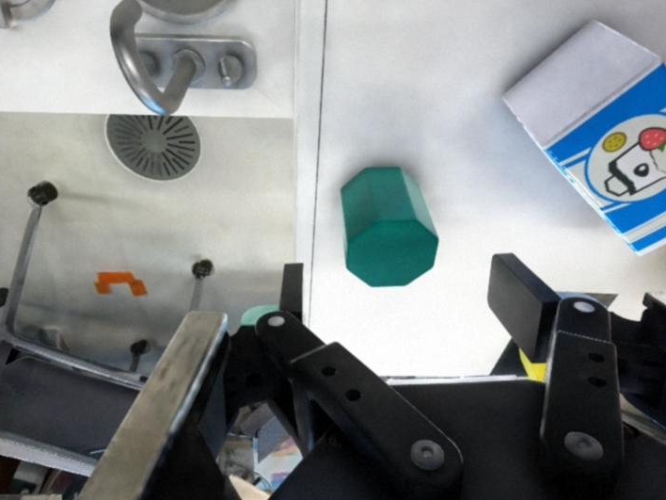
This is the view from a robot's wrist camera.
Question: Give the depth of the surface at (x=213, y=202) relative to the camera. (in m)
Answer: 1.199

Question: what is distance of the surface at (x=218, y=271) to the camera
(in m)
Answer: 1.369

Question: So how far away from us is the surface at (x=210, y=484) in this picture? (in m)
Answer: 0.075

